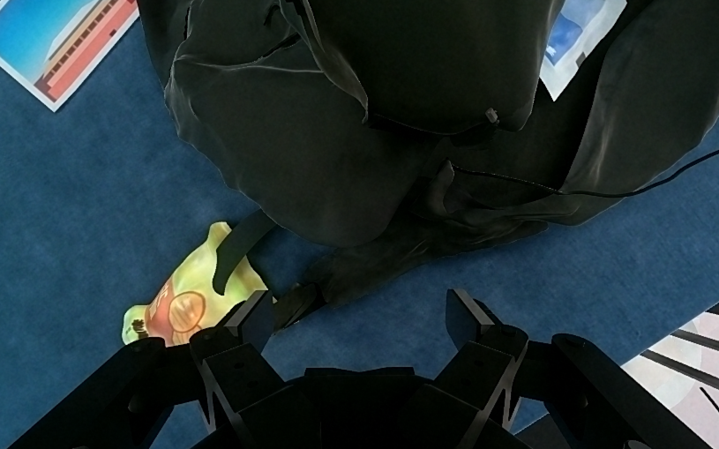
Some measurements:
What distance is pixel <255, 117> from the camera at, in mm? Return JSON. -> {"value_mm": 147}
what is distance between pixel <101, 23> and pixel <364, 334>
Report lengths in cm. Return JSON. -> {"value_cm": 31.3}
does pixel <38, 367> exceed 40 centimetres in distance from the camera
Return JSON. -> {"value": false}
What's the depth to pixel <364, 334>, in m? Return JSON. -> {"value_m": 0.221}
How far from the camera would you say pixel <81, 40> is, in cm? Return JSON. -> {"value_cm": 23.2}
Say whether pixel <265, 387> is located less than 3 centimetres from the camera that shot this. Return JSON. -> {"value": false}
